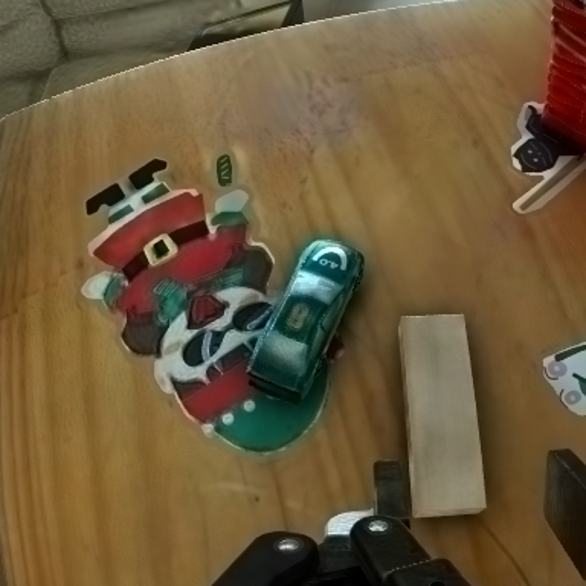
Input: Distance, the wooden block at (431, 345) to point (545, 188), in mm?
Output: Just about 112 millimetres.
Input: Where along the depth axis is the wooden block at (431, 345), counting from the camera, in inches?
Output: Maybe 8.6 inches.
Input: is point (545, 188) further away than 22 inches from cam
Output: no
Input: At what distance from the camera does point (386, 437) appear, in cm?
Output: Roughly 21.9 centimetres from the viewpoint.
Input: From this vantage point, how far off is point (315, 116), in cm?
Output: Its depth is about 30.5 centimetres.
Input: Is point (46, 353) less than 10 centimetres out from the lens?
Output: no
